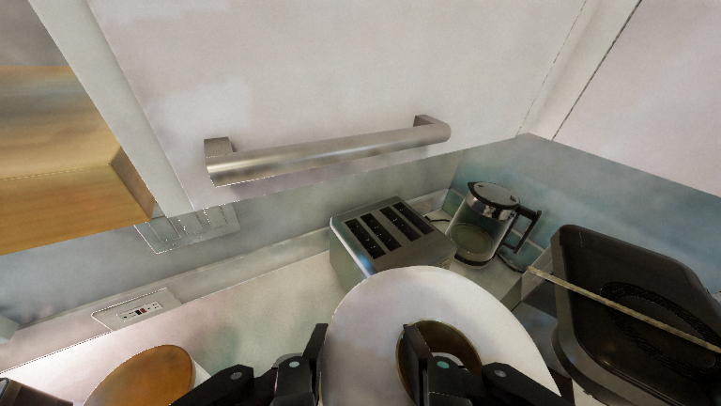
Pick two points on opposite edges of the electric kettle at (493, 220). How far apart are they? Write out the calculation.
Actual size ≈ 26.4 cm
Opposite edges: (471, 265), (509, 190)
Apparent size = √((509 − 471)² + (265 − 190)²) = 84 px
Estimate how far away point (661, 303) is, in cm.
28.2
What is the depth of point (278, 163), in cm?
11.8
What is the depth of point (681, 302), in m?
0.283
